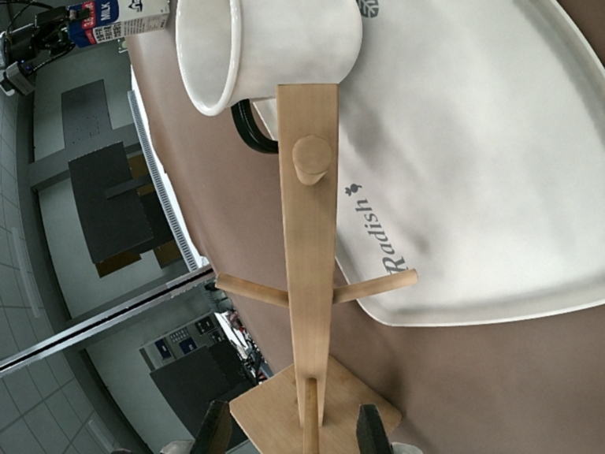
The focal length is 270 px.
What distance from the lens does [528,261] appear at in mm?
106

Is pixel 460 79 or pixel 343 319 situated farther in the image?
pixel 343 319

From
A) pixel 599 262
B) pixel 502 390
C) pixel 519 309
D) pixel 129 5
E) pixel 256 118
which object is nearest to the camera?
pixel 599 262

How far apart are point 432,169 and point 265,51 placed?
108 mm

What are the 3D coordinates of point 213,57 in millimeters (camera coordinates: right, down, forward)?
(-62, -120, 156)

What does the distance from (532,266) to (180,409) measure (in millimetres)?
1513

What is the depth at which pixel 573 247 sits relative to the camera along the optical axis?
0.083m

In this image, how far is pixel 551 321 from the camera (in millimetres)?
102

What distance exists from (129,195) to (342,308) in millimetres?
1312

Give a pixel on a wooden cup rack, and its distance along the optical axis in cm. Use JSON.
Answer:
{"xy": [312, 404], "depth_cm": 16.0}

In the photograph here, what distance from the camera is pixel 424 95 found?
0.123 m

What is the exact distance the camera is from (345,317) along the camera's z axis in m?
0.280

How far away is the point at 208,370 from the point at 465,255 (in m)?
1.401

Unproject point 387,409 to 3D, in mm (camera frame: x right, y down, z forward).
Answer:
(103, 223, 265)

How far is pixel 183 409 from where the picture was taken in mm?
1061

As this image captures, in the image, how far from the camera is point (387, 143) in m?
0.157

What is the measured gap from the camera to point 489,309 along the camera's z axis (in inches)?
5.12

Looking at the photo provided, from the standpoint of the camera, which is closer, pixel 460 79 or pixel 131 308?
pixel 460 79
